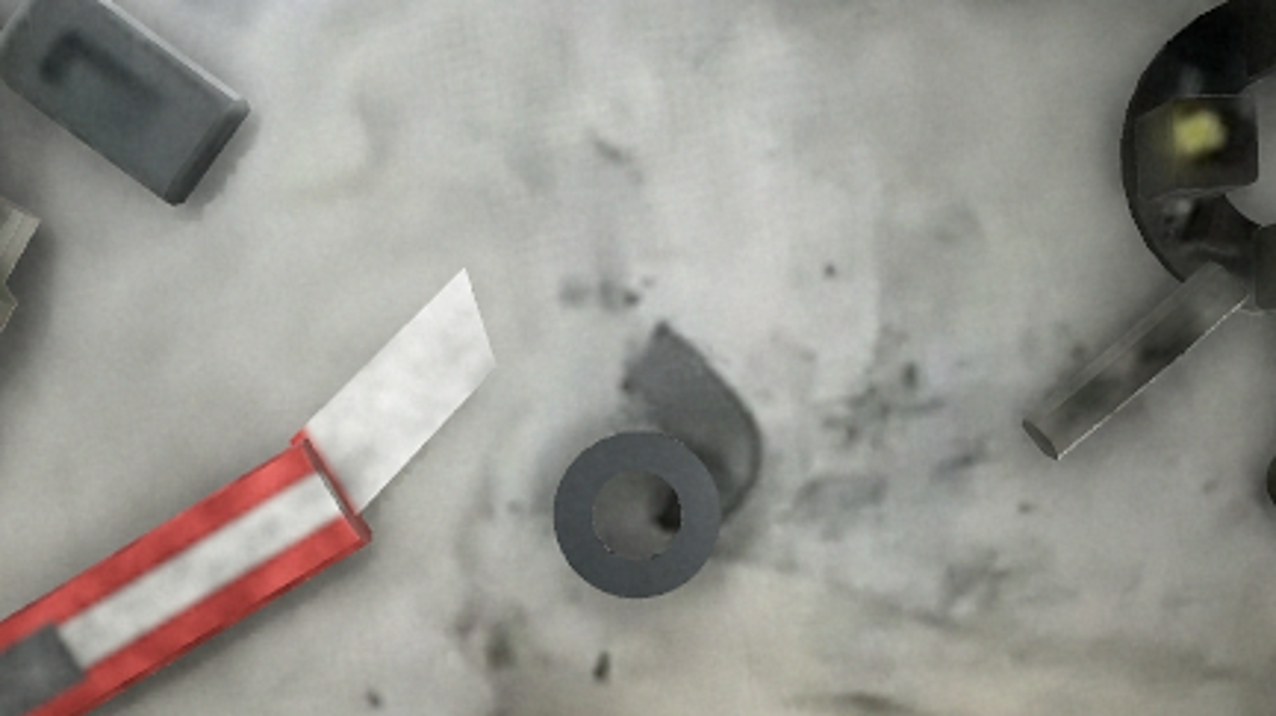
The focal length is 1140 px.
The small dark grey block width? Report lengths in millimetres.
21

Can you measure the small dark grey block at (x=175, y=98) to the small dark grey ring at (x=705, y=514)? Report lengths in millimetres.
106

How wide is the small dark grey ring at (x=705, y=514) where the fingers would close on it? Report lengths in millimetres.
26

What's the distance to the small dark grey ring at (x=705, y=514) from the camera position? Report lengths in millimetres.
176

